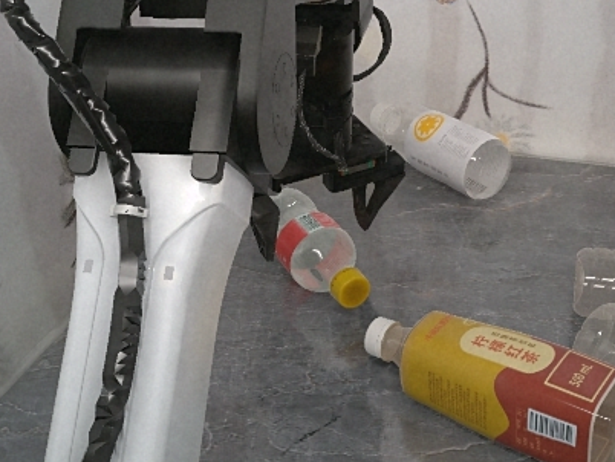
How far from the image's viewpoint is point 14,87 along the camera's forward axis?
69.1 cm

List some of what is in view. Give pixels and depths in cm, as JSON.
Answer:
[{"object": "clear plastic bottle", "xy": [299, 239], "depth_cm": 71.3}]

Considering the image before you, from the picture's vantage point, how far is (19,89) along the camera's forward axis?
696 mm

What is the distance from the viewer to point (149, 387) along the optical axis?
0.314m

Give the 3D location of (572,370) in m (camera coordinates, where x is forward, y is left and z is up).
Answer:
(0.533, -0.172, -0.090)

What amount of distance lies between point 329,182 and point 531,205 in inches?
10.75

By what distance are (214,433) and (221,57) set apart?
355 mm

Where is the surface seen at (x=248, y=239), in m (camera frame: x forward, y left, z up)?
(0.820, 0.057, -0.007)

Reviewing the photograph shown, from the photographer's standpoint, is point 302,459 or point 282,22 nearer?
point 282,22

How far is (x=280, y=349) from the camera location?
0.681m

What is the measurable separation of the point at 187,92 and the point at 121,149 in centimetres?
3.5

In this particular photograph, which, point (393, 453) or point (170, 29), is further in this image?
point (393, 453)

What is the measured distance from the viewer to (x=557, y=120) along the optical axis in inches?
36.58

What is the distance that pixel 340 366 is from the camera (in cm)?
65.8

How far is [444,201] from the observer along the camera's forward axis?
85.1 cm

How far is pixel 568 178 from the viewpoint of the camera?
2.856 ft

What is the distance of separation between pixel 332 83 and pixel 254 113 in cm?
28.9

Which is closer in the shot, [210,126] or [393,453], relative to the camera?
[210,126]
